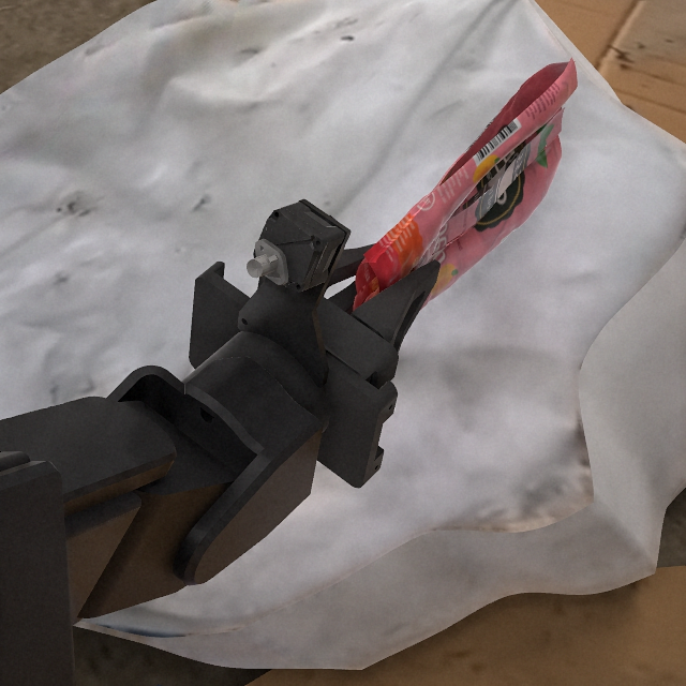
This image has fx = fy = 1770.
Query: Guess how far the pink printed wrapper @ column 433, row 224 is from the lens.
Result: About 31.2 inches
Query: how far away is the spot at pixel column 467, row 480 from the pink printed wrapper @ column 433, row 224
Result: About 5.2 inches
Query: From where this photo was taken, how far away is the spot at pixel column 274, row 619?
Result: About 31.6 inches
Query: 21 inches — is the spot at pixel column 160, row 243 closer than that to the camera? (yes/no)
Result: No
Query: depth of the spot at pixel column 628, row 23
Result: About 51.7 inches
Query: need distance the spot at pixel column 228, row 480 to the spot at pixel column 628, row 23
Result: About 28.5 inches
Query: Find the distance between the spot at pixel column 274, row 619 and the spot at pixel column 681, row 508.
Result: About 11.3 inches
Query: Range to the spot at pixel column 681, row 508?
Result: About 38.8 inches
